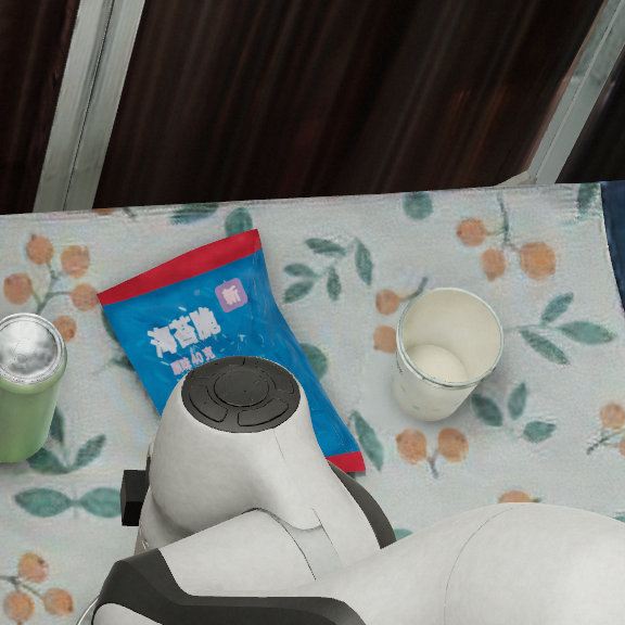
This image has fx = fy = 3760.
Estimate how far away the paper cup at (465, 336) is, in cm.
257.8
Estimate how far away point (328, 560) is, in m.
2.148
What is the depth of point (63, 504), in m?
2.503
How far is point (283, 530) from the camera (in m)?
2.151
